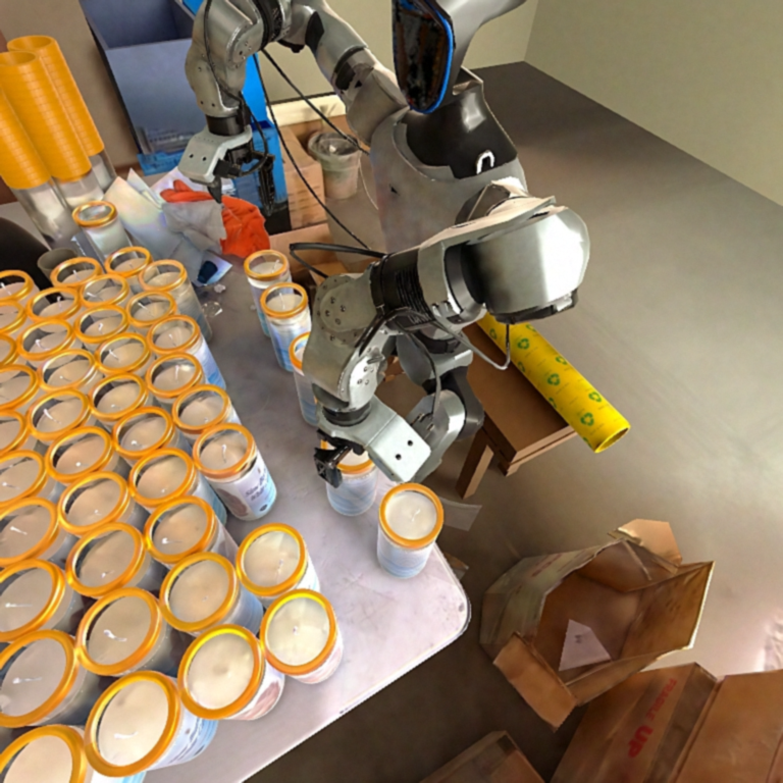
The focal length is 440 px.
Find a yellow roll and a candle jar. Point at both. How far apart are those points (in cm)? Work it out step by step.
Yellow roll: at (566, 379), depth: about 101.3 cm
Candle jar: at (143, 740), depth: about 36.7 cm
Offset in the image plane: about 68.2 cm
Depth offset = 101.3 - 36.7 = 64.6 cm
Distance = sqrt(offset in the image plane^2 + depth offset^2) = sqrt(68.2^2 + 64.6^2) = 93.9 cm
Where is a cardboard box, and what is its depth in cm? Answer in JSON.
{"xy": [627, 603], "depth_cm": 124.0}
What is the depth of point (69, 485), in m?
0.474
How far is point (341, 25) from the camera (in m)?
0.574
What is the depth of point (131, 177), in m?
0.875
